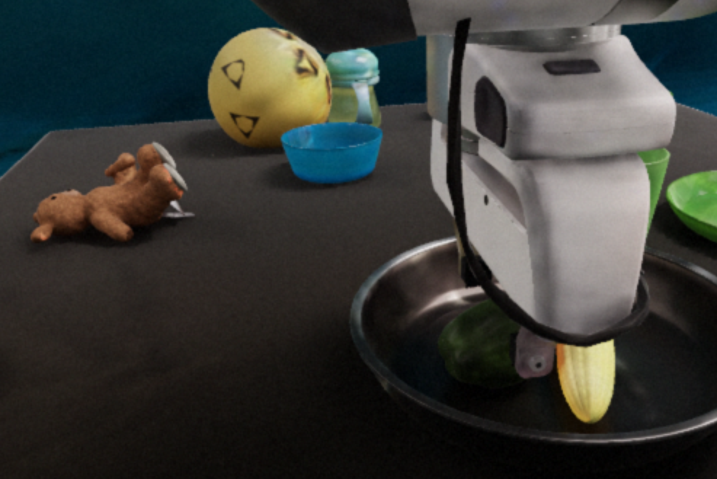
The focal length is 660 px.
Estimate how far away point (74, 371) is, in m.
0.42
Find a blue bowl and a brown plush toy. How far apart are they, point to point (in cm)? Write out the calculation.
Blue bowl: at (330, 146), depth ≈ 81.1 cm
Brown plush toy: at (127, 210), depth ≈ 61.2 cm
Gap across the image ≈ 19.3 cm
Depth gap = 81.1 - 61.2 = 19.9 cm
Total distance = √(gap across the image² + depth gap²) = √(19.3² + 19.9²) = 27.7 cm
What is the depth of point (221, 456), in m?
0.34
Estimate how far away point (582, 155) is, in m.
0.24
